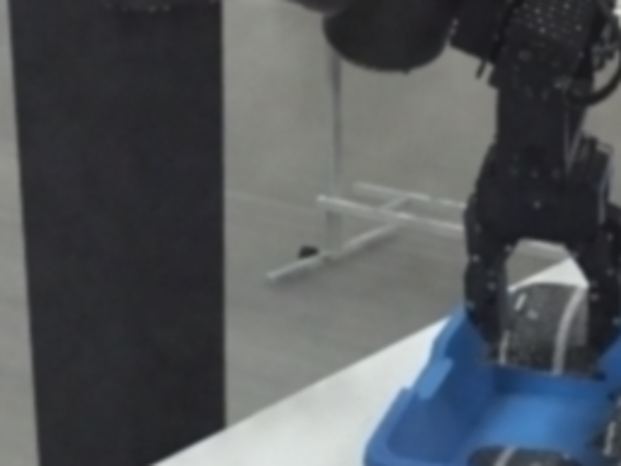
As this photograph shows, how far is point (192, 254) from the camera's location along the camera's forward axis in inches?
60.61

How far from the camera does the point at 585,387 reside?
1097 millimetres

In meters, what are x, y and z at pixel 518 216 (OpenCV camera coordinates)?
(0.129, -0.011, 0.897)

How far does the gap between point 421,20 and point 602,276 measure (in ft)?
0.718

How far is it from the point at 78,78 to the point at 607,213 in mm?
697

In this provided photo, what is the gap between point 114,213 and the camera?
1.464 m

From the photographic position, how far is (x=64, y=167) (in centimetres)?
149.5

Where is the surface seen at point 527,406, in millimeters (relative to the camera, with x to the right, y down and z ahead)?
(166, 133, 1093)

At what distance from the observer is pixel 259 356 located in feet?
10.369

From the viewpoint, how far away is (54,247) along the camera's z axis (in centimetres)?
153.5

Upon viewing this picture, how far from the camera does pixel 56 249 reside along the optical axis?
1.534m

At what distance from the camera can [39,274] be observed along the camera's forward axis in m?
1.561

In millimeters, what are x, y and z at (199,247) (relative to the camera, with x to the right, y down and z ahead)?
(-116, 16, 1546)

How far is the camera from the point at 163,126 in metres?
1.466
